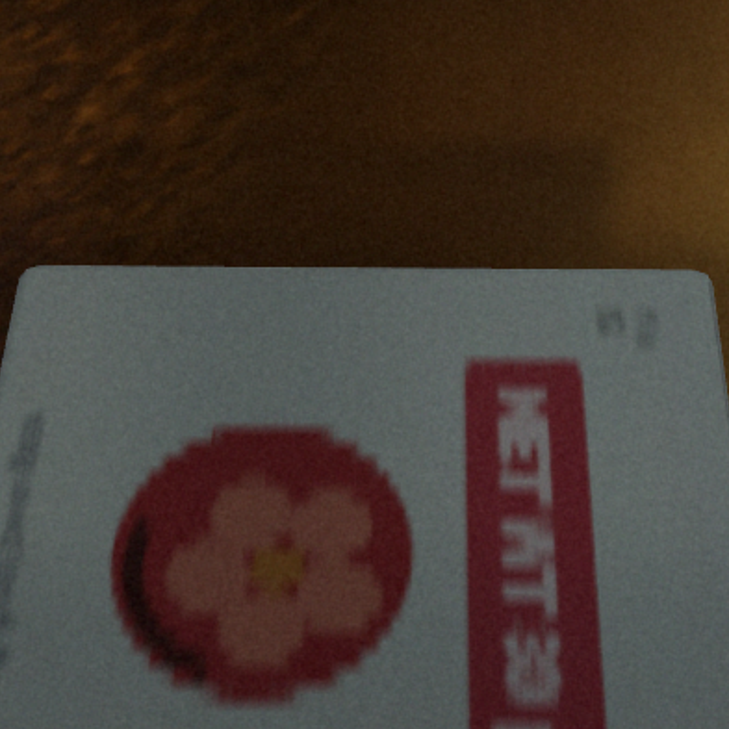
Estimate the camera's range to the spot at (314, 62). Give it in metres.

0.136 metres.

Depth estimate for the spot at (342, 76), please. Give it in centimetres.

13.7 centimetres.

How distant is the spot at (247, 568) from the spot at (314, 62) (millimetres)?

55 millimetres.

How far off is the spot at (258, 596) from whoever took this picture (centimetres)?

9.3 centimetres.

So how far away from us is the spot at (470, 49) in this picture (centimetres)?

13.5 centimetres.

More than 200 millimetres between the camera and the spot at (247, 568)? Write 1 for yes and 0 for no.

0

